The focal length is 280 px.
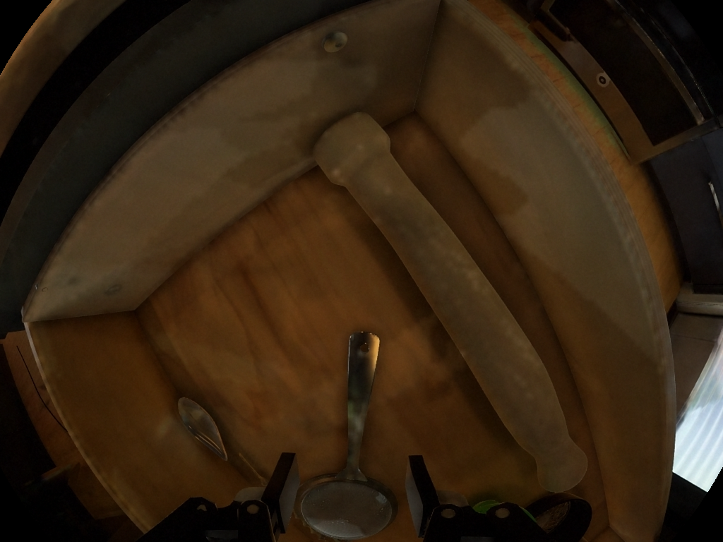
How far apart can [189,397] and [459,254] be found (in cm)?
19.4

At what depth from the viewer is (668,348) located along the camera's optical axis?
2.72 inches

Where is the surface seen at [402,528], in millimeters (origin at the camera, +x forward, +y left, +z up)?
(156, -33, -203)

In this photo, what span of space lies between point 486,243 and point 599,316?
81 mm

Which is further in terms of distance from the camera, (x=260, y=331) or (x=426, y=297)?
(x=260, y=331)

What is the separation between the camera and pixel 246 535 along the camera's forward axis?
56 mm

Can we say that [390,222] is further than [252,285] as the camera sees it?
No

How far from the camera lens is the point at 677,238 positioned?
0.732m

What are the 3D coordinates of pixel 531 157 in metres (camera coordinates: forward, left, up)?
(0.100, -0.073, 0.049)

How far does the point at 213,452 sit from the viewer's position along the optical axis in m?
0.151

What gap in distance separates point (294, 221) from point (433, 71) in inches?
4.55

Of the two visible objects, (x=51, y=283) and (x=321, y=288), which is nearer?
(x=51, y=283)

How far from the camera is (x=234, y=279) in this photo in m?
0.161

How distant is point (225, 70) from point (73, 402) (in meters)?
0.164

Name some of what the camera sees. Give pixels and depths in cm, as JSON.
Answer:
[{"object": "small round strainer", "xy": [360, 513], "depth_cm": 14.2}]

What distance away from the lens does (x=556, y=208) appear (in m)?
0.104

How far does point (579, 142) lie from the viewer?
0.071 m

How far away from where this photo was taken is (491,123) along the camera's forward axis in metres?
0.109
